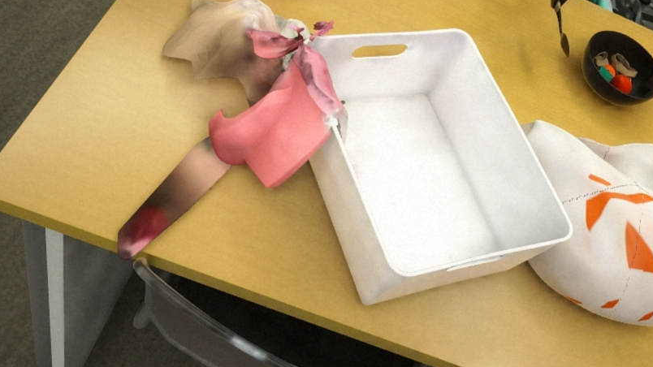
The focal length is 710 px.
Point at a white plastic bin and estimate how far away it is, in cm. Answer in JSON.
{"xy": [490, 209], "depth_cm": 110.6}
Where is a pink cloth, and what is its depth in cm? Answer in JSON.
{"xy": [272, 153], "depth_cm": 97.5}
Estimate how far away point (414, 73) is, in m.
1.17
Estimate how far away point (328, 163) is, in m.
0.97
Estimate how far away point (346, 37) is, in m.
1.02
